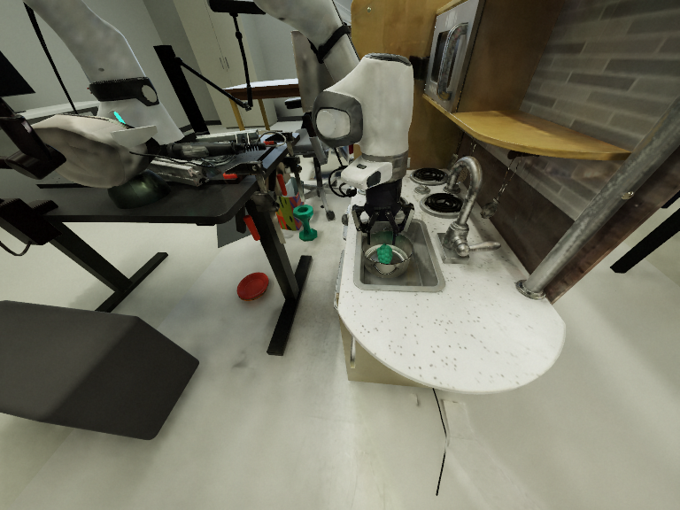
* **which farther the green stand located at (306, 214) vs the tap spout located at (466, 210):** the green stand
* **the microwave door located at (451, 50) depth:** 40.0cm
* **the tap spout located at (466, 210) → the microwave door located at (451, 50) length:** 30.5cm
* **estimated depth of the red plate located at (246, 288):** 116.4cm
